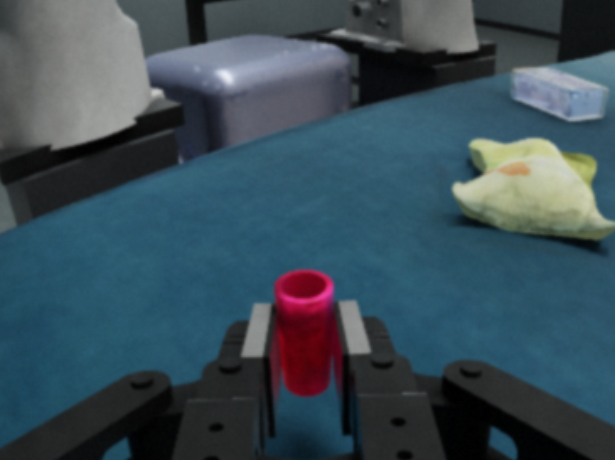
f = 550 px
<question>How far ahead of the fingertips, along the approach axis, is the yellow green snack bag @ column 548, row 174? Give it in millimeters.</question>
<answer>137 millimeters.</answer>
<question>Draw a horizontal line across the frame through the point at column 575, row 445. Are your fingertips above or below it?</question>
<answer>Above.</answer>
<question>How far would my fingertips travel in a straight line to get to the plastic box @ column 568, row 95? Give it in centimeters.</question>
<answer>42.5 centimeters.</answer>
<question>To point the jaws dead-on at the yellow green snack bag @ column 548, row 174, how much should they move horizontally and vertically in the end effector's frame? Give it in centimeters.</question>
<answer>Right by 13.1 centimeters, up by 3.3 centimeters.</answer>
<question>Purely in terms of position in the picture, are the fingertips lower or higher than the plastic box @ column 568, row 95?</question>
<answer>Lower.</answer>
